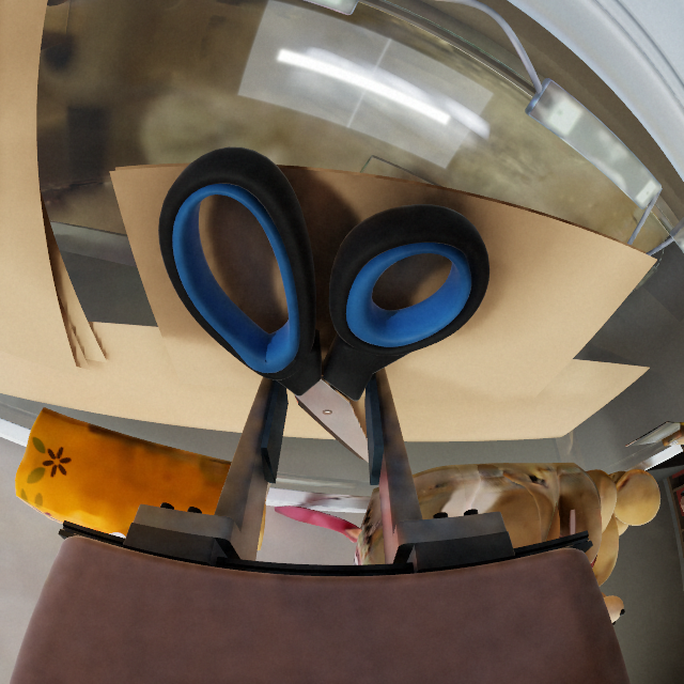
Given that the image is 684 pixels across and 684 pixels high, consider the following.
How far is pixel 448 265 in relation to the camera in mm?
104

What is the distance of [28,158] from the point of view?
60mm

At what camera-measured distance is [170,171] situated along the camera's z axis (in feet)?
0.249

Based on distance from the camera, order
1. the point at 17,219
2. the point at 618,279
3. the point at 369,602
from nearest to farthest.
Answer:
the point at 369,602 < the point at 17,219 < the point at 618,279

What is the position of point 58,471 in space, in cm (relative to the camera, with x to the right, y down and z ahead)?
(-21.1, 9.6, 18.8)

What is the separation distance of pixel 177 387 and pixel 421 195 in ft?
0.499

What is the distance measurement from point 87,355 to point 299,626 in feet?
0.523

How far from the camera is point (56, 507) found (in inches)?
6.95

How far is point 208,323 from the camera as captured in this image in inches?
3.85

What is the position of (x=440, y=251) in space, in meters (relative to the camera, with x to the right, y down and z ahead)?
(0.023, -0.021, 0.078)

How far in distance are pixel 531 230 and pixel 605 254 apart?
3.5 cm

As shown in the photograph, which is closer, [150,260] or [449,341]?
[150,260]

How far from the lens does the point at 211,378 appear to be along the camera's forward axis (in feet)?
0.503

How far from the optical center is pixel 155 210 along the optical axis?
0.085 meters

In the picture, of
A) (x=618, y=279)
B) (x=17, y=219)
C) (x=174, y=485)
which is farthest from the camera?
(x=174, y=485)

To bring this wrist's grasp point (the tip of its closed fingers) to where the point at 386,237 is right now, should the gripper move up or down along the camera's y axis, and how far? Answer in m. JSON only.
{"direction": "up", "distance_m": 0.041}

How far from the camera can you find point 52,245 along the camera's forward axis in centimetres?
9.2

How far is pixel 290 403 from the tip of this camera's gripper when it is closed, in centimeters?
4.7

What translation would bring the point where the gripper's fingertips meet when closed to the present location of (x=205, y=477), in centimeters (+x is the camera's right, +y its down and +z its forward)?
(-9.9, 8.7, 10.1)

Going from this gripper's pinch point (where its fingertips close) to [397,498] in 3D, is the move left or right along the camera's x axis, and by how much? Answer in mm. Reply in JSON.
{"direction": "right", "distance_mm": 21}

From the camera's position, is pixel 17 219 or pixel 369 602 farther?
pixel 17 219

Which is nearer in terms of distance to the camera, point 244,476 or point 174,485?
point 244,476

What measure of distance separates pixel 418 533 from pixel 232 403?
0.454 feet

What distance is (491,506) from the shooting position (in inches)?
9.28

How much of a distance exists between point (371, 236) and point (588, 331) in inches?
4.58

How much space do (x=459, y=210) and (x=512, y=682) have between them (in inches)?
4.33

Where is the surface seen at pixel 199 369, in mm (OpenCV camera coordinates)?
(-63, 12, 147)
